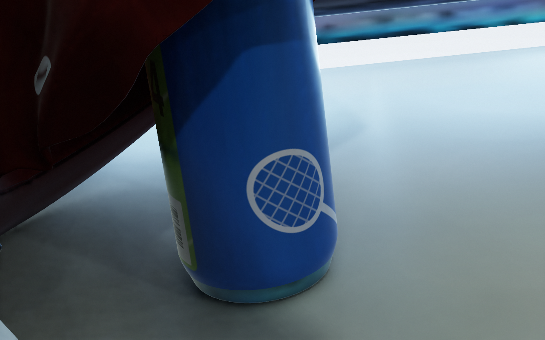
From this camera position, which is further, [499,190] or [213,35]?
[499,190]

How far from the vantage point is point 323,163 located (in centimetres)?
47.4

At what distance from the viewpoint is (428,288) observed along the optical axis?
479 mm

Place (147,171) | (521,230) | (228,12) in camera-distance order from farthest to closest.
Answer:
(147,171) → (521,230) → (228,12)

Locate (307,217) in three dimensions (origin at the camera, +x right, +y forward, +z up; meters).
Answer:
(0.014, 0.470, -0.019)

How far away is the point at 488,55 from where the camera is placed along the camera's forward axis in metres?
0.725

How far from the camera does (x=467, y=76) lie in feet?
2.286

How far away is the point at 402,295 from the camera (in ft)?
1.564

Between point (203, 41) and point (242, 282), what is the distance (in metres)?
0.104

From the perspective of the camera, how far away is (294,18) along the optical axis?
440mm

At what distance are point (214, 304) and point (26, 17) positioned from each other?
14.6cm

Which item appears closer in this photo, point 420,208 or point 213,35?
point 213,35

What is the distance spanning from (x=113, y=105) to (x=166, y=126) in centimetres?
7.3

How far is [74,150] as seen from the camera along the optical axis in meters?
0.536

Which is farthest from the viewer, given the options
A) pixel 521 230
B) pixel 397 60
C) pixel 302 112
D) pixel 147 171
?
pixel 397 60

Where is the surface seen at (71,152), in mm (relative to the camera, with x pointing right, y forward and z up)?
(-93, 535, 8)

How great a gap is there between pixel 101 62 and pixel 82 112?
22 mm

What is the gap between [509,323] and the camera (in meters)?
0.448

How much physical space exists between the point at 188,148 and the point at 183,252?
54 millimetres

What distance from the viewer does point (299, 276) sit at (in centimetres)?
47.8

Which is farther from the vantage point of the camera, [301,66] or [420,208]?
[420,208]

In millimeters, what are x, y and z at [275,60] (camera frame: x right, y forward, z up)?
(1, 439, 42)

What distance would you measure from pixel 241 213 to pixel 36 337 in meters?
0.103
